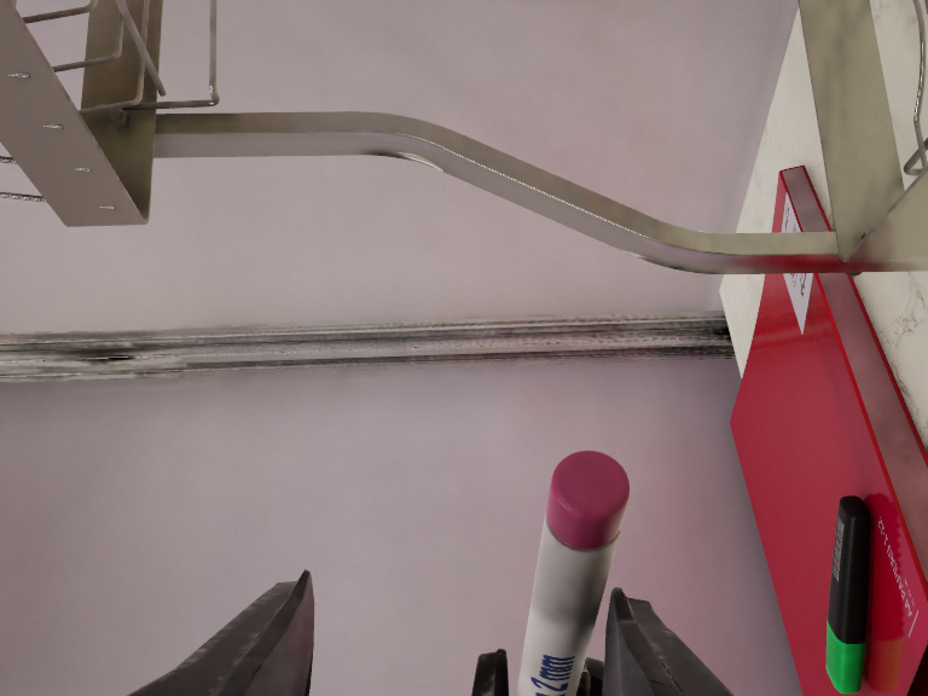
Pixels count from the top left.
fingertip-to-silver metal dish rack at pixel column 83, row 174 lateral offset - left by 13.8 centimeters
the silver metal dish rack at pixel column 83, row 174 camera depth - 37.4 centimeters
